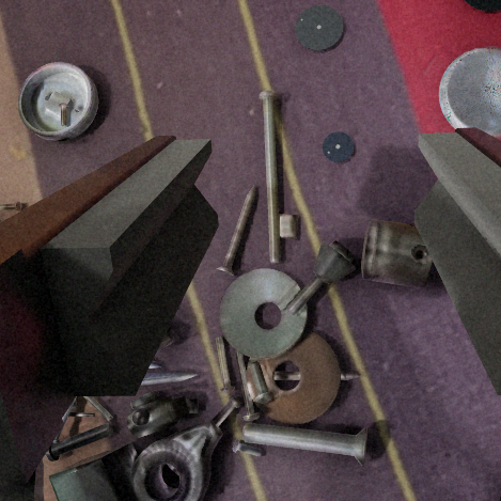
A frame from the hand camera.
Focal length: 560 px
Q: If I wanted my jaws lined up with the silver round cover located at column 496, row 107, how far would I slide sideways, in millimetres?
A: About 58 millimetres right.
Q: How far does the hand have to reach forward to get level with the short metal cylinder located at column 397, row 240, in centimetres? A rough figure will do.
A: About 3 centimetres, forward only.
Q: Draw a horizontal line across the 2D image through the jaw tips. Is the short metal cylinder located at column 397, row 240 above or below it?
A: The short metal cylinder located at column 397, row 240 appears below the jaw tips in the 2D image.
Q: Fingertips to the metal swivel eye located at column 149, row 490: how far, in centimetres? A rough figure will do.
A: The metal swivel eye located at column 149, row 490 is 11 centimetres away.
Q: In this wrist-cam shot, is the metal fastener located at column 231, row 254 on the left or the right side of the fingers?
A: Going by the photo, left.
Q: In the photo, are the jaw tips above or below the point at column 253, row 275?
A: The jaw tips appear above the point at column 253, row 275 in the photo.
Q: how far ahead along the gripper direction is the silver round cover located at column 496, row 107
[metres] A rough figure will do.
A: It's 0.07 metres.
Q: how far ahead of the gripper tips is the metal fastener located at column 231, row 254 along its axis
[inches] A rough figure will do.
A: 2 inches more.
